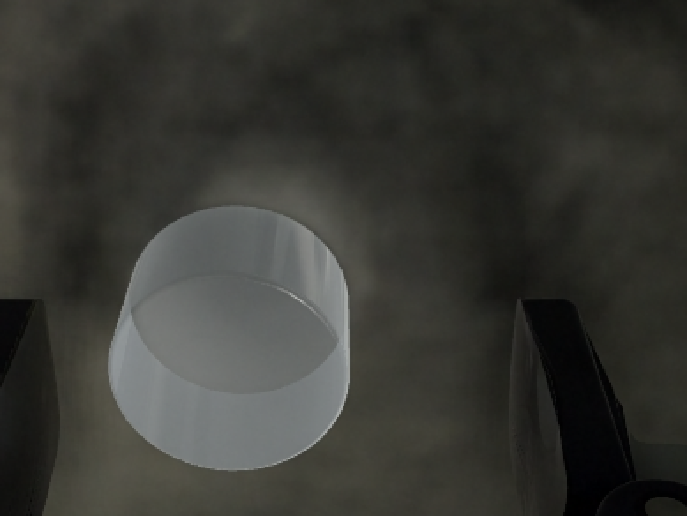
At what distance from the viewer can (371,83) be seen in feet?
0.490

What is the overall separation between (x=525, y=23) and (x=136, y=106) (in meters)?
0.048

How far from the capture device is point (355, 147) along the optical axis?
15.4 cm

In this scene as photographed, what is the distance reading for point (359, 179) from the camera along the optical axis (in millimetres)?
156

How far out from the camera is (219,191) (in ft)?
0.513

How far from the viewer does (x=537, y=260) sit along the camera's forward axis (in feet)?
0.530

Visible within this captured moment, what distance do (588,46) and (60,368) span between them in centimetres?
8.3

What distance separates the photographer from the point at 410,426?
0.174m

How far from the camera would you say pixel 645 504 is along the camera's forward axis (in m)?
0.111

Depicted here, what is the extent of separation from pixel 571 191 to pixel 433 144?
0.019m

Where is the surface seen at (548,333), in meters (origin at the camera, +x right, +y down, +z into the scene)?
(0.024, 0.009, 0.140)

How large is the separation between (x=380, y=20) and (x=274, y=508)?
7.6 centimetres

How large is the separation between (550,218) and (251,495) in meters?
0.061

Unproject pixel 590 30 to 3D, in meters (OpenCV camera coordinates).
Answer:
(0.030, -0.027, 0.146)

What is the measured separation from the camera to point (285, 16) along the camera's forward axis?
5.72 inches

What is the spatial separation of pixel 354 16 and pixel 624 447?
0.194 feet

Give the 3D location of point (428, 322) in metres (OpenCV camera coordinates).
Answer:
(0.012, 0.009, 0.166)

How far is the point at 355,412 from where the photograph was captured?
0.568ft
